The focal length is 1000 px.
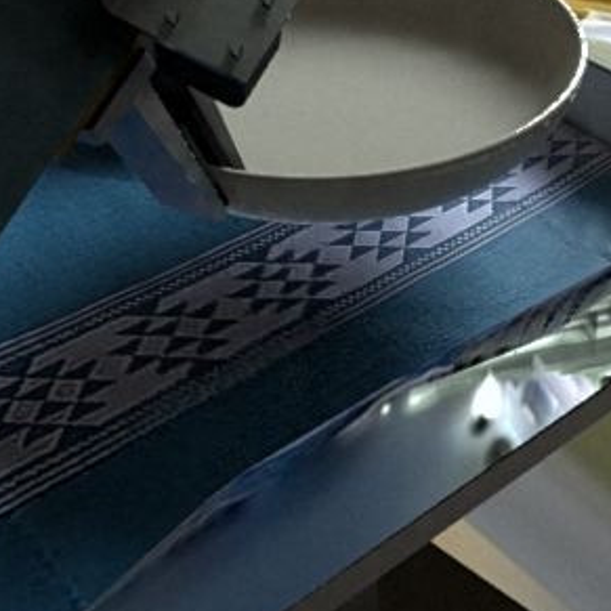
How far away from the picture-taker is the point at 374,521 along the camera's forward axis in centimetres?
30.4

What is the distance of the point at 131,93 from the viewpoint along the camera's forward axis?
0.851 ft

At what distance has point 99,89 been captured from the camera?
0.245 metres

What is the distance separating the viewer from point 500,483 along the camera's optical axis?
339 mm

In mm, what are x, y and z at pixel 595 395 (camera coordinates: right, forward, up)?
(104, 350, -33)

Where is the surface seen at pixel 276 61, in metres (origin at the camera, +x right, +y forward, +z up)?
(-0.011, 0.429, 0.102)

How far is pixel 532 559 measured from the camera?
1.899 ft

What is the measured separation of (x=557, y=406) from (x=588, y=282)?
4.6 cm

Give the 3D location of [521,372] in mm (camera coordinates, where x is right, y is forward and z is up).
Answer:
(70, 318, -22)

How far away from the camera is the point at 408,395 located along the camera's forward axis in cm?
28.6

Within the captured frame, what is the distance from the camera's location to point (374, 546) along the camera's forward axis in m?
0.310

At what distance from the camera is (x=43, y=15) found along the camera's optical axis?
22.3 centimetres

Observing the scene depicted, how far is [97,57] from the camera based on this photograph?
0.241m
